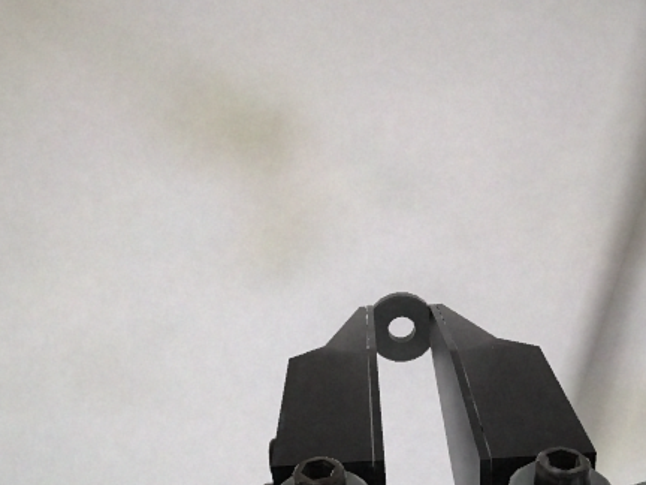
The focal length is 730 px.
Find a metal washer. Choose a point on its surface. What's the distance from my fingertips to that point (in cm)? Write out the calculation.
Where the fingertips would meet: at (400, 316), depth ≈ 13.9 cm
Metal washer: at (411, 303), depth ≈ 13.4 cm
Forward = object depth - fingertip depth = 13.4 - 13.9 = -0.5 cm
Right of the fingertips ≈ 0.2 cm
Down from the fingertips ≈ -0.2 cm
Straight-line distance = sqrt(forward^2 + right^2 + down^2) = sqrt((-0.5)^2 + 0.2^2 + (-0.2)^2) = 0.6 cm
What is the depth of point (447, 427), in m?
0.11
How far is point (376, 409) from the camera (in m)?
0.09
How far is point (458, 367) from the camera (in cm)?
9.8
